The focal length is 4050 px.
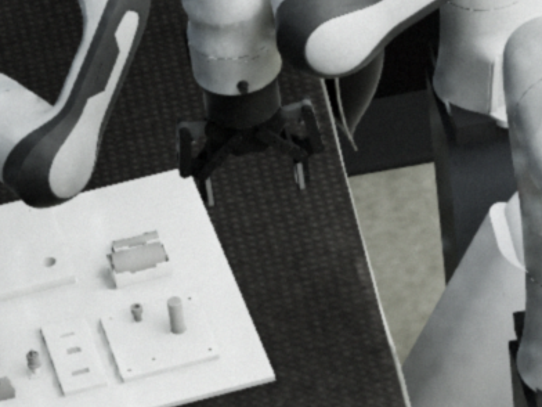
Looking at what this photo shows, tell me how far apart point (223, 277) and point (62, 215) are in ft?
0.740

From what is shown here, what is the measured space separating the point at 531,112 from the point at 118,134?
79.7 cm

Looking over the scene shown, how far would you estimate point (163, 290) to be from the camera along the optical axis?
4482 millimetres

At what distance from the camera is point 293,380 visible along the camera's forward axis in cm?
435.7

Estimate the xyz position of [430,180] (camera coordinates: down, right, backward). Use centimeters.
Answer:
(-3.3, 23.0, -583.9)

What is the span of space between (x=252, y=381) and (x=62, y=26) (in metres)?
0.708

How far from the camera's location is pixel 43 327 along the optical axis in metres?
4.441

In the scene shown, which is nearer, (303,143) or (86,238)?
(303,143)

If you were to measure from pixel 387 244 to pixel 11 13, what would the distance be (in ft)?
3.260

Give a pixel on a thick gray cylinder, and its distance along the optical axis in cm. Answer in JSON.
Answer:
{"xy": [138, 254], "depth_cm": 448.5}

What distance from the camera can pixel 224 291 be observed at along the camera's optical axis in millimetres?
4470

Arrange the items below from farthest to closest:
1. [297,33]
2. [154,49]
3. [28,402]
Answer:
[154,49]
[28,402]
[297,33]

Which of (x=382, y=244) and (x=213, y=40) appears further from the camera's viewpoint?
(x=382, y=244)

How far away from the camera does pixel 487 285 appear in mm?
4525

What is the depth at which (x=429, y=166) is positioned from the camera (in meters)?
5.863

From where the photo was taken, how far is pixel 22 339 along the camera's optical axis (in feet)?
14.572

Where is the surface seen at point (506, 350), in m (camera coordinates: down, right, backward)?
(0.166, 0.266, -4.564)

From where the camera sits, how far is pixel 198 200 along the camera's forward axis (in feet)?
15.083
